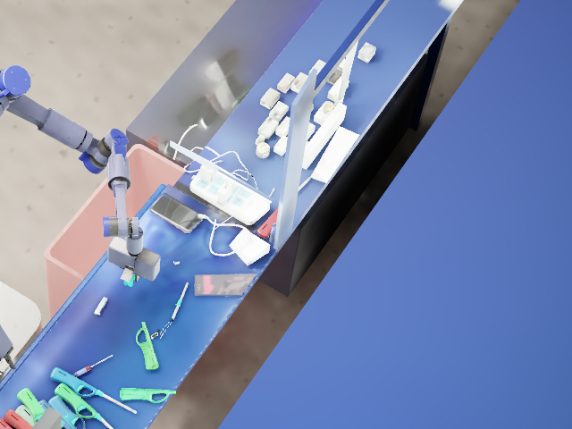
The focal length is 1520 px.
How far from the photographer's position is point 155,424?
511.9cm

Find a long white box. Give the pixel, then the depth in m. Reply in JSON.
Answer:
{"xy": [323, 133], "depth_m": 4.791}

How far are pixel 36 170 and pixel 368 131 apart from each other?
1.261m

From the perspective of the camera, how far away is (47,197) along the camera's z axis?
5551mm

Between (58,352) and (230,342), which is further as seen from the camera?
(230,342)

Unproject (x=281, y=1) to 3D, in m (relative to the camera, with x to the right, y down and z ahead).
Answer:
(-0.018, -0.774, 5.528)

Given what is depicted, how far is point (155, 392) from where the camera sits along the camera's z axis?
4.341 metres

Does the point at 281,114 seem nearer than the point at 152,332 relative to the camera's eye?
No

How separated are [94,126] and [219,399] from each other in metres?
1.212

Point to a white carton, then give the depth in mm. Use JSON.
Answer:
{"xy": [327, 160], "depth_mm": 4742}

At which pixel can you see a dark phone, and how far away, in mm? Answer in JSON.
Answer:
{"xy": [167, 210], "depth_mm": 4666}

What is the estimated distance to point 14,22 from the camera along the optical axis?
5.957 meters

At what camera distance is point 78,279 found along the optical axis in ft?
15.954

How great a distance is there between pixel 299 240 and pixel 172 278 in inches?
26.74

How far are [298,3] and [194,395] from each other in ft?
4.821

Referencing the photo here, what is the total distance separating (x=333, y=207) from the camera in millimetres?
5333

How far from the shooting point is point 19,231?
17.925 ft

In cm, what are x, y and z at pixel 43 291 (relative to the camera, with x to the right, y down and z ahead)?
(-85.1, 27.1, 534.5)

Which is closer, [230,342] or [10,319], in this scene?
[10,319]

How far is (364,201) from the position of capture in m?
5.667
